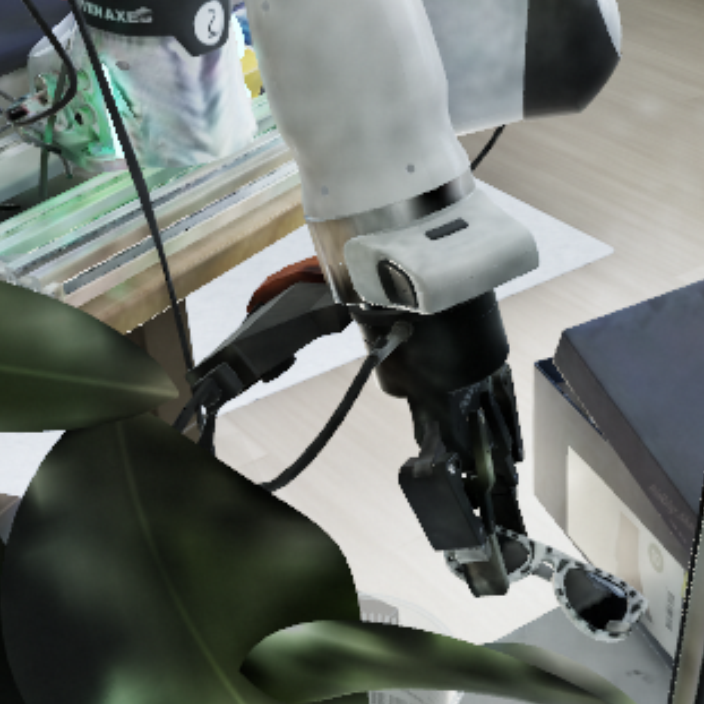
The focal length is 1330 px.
### which one closer to camera, the sunglasses near 601,616 or the point at 673,689?
The point at 673,689.

### Need depth of the point at 399,202 from the camera.
Approximately 25.4 inches.

### Can you estimate how far the point at 132,250 is from the sunglasses near 601,616?
Approximately 20.1 inches.

